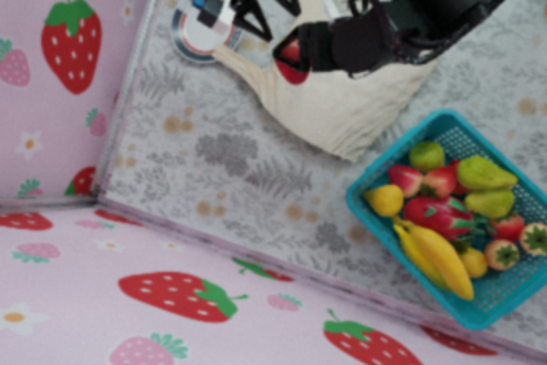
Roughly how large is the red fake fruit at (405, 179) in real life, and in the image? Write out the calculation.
Actual size ≈ 6.2 cm
Opposite edges: (405, 166), (405, 197)
Size in pixels = 197 - 166 = 31 px
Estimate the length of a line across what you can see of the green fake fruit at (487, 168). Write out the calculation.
Actual size ≈ 5.2 cm
Opposite edges: (487, 158), (487, 187)
Size in pixels = 187 - 158 = 29 px
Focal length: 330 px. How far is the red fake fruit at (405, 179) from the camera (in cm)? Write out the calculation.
Depth = focal length * actual size / size in pixels = 330 * 6.2 / 31 = 66.0 cm
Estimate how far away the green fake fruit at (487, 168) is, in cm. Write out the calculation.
Depth = focal length * actual size / size in pixels = 330 * 5.2 / 29 = 59.2 cm
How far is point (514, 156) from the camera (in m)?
0.689
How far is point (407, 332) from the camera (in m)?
0.668
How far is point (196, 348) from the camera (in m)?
0.393
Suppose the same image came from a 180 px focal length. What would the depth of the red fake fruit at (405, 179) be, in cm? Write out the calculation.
Depth = focal length * actual size / size in pixels = 180 * 6.2 / 31 = 36.0 cm
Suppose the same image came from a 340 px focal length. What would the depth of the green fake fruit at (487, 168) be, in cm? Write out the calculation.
Depth = focal length * actual size / size in pixels = 340 * 5.2 / 29 = 61.0 cm
